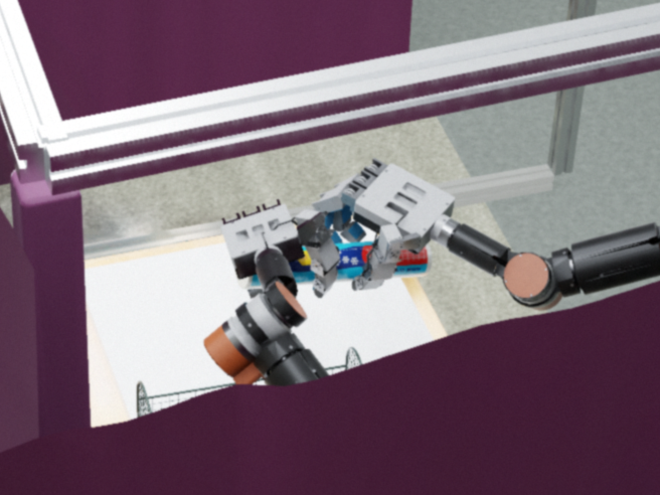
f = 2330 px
Prompt: Quick one: depth of the spot at [55, 116]? Give it in cm. A rough figure will do.
Response: 183 cm

Prompt: Work out how far the spot at [64, 165] is from the camera's viewpoint. Give it in cm. A rough figure will do.
Response: 181 cm

Prompt: Distance between the spot at [430, 109] and the spot at [55, 116] please
Give it in cm. A rough figure will do.
Response: 31 cm

Prompt: Which one's further back, the spot at [552, 124] or the spot at [418, 111]?
Response: The spot at [552, 124]

Prompt: Can you tell how far the spot at [147, 147] is from the camera? Give it in cm. A rough figure will do.
Response: 183 cm

